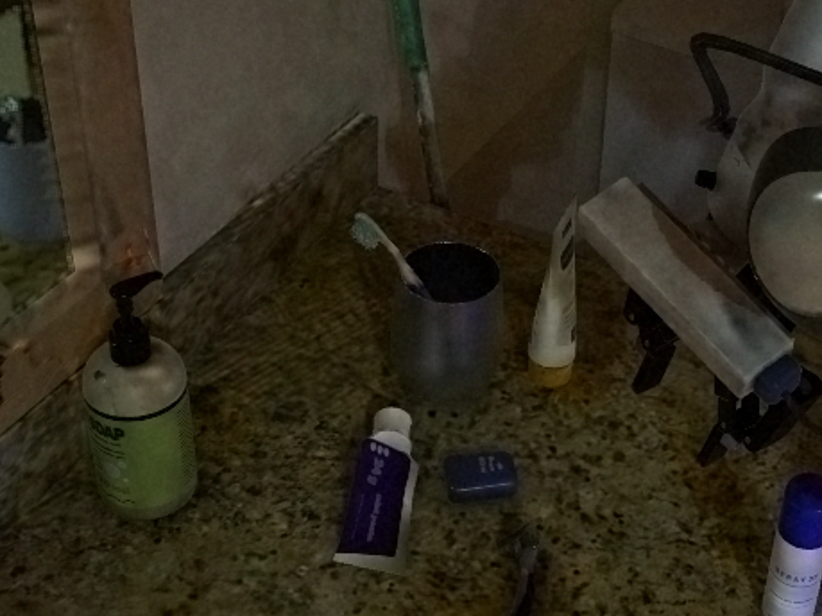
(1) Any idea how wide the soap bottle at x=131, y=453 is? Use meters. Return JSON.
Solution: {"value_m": 0.066}
